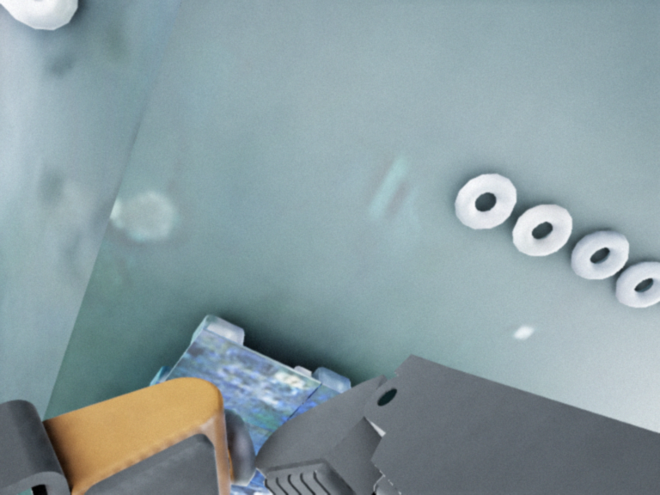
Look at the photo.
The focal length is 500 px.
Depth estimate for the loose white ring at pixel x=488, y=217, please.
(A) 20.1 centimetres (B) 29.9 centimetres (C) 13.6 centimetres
(C) 13.6 centimetres
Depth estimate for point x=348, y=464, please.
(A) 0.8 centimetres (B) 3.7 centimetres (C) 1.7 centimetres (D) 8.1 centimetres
(D) 8.1 centimetres
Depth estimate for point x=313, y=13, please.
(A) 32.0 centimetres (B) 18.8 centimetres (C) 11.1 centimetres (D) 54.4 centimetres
(C) 11.1 centimetres
